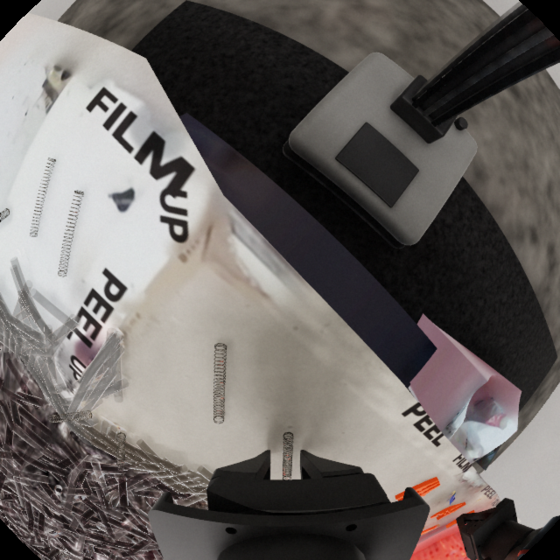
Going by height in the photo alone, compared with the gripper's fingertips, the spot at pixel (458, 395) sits higher.
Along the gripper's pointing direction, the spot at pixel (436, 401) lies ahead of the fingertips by 270 mm.
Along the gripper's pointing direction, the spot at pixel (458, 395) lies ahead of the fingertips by 204 mm.
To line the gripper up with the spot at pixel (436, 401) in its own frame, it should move 312 mm right and 80 mm down.
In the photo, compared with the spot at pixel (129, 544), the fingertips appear higher.
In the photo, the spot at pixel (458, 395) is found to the right of the gripper.
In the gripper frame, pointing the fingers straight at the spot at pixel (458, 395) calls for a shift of 318 mm right and 53 mm down.
